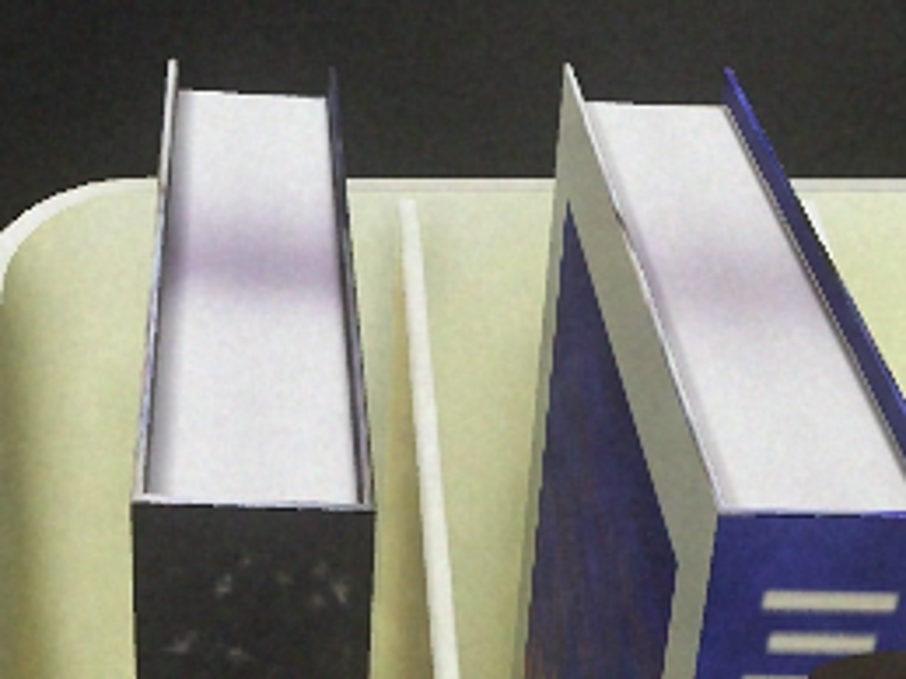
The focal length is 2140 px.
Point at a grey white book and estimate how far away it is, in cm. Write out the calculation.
Position in the image: (285, 397)
Edges: (133, 595), (373, 595)
Size in pixels = 373 − 133 = 240 px
Physical size ≈ 3.2 cm
Distance = focal length × physical size ÷ size in pixels = 2140 × 3.2 ÷ 240 = 28.5 cm
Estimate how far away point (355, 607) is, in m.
0.284
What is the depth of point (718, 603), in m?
0.282
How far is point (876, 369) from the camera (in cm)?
31.2
